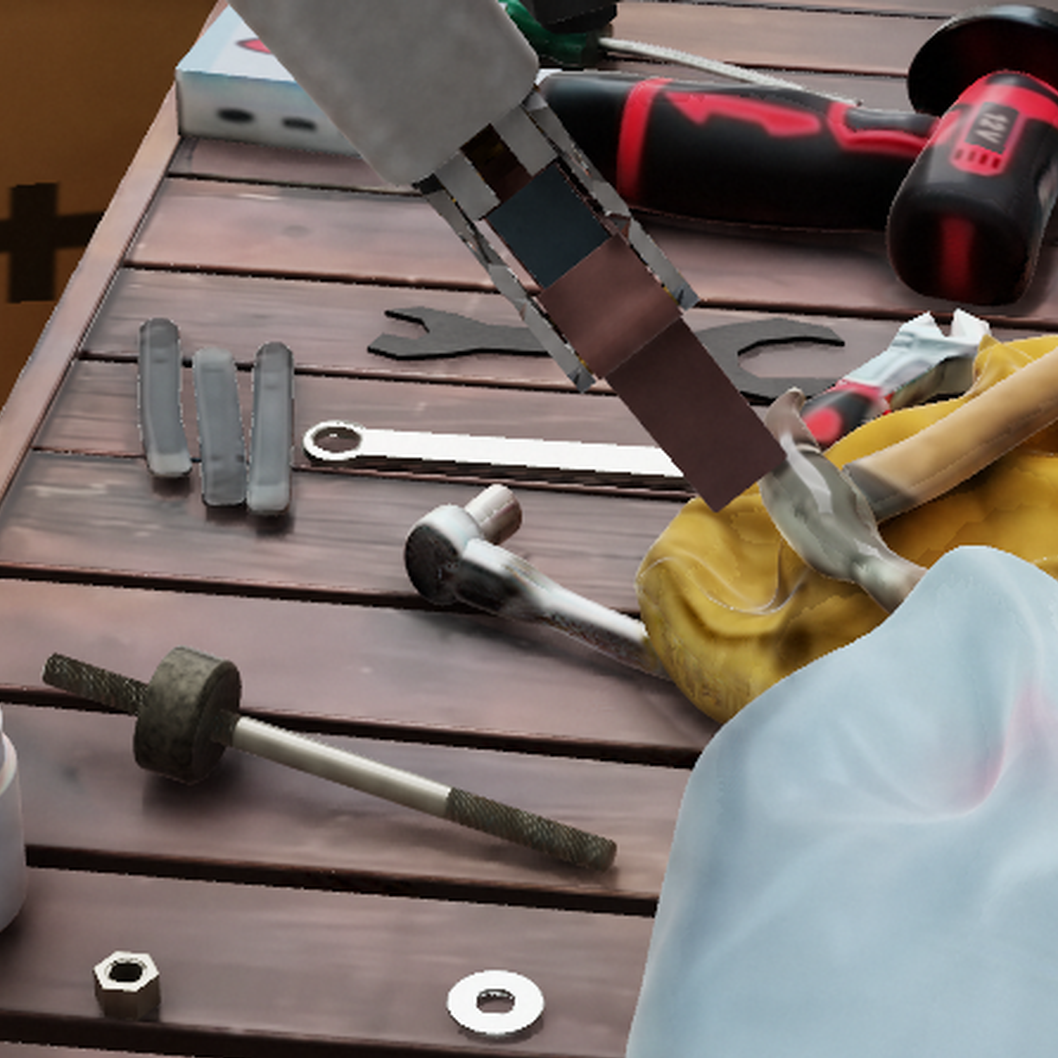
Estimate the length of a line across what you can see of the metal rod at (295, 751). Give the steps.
Actual size ≈ 17.2 cm
Opposite edges: (42, 667), (613, 857)
Size in pixels = sqrt((613 - 42)^2 + (857 - 667)^2) = 602 px
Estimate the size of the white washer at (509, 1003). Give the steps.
Actual size ≈ 2.4 cm
Opposite edges: (448, 1003), (543, 1003)
Size in pixels = 543 - 448 = 95 px
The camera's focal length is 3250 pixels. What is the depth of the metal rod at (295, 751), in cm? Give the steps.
Distance = focal length * actual size / size in pixels = 3250 * 17.2 / 602 = 92.9 cm
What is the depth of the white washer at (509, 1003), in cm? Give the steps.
Distance = focal length * actual size / size in pixels = 3250 * 2.4 / 95 = 82.1 cm
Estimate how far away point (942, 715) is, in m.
0.701
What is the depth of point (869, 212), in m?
1.200
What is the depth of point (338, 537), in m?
1.031
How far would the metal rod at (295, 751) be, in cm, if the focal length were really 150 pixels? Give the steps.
Distance = focal length * actual size / size in pixels = 150 * 17.2 / 602 = 4.3 cm
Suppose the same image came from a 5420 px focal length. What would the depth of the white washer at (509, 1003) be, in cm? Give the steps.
Distance = focal length * actual size / size in pixels = 5420 * 2.4 / 95 = 136.9 cm
